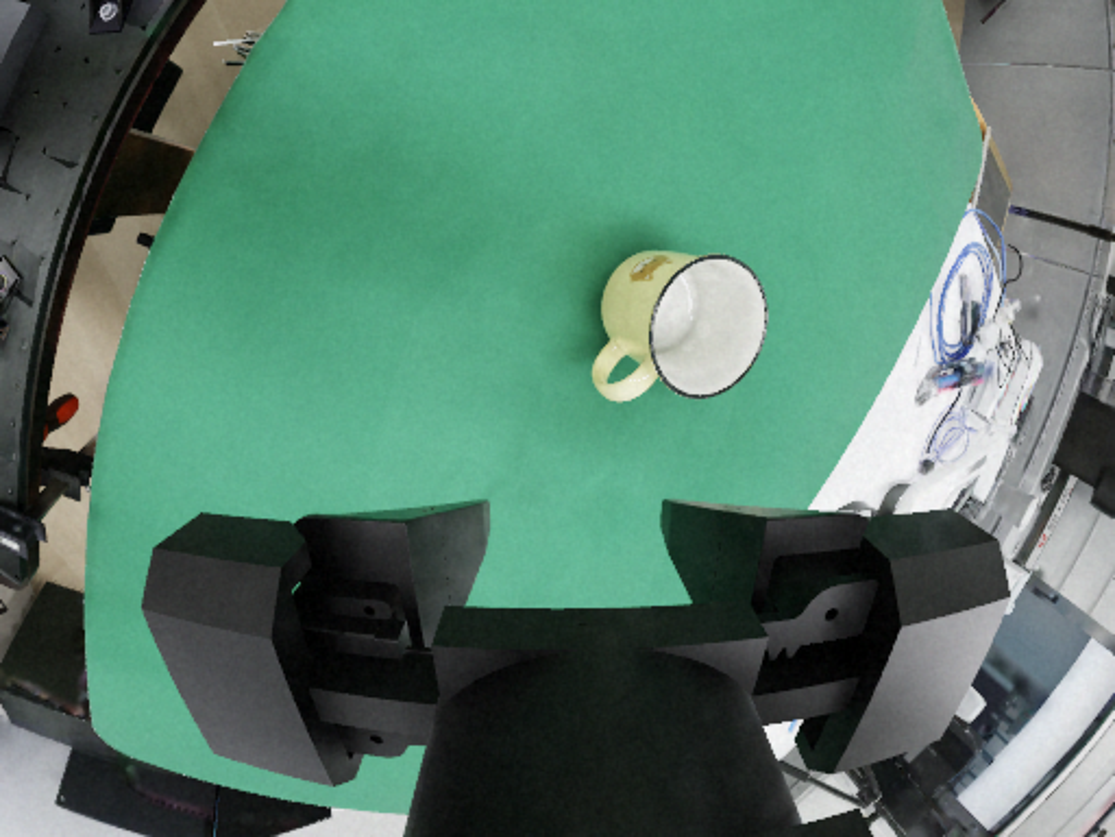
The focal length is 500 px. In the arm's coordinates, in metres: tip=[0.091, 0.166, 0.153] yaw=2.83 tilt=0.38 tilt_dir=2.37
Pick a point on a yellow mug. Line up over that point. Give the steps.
Yellow mug: at (645, 321)
Where the gripper would land: (469, 353)
Gap right in the image ≈ 0.098 m
Gap up in the image ≈ 0.032 m
Image right, in the arm's axes = (cos(yaw), sin(yaw)) = (cos(2.83), sin(2.83)) = (-0.952, 0.307)
Image up, in the arm's axes = (-sin(yaw), cos(yaw)) = (-0.307, -0.952)
Move = gap right × image right + gap up × image up = 0.098 × (-0.952, 0.307) + 0.032 × (-0.307, -0.952) = (-0.103, 0.000) m
New position = tip + move = (0.091, 0.166) + (-0.103, 0.000) = (-0.012, 0.166) m
Distance to move = √((-0.103)² + 0.000²) = 0.103 m
Lined up to begin with (within 0.02 m)? 0.103 ≥ 0.02, so no
